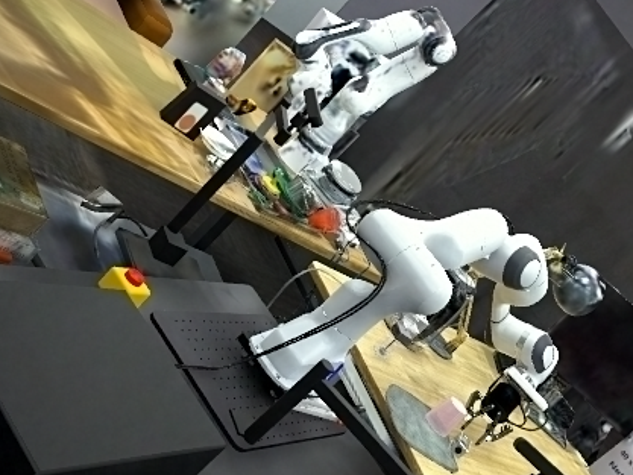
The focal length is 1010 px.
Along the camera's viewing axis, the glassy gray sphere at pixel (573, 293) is 281 centimetres out.
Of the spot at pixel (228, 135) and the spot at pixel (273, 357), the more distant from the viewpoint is the spot at pixel (228, 135).
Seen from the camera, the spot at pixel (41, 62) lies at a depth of 260 centimetres.
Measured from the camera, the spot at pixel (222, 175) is 230 centimetres away.
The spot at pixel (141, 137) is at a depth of 273 centimetres.
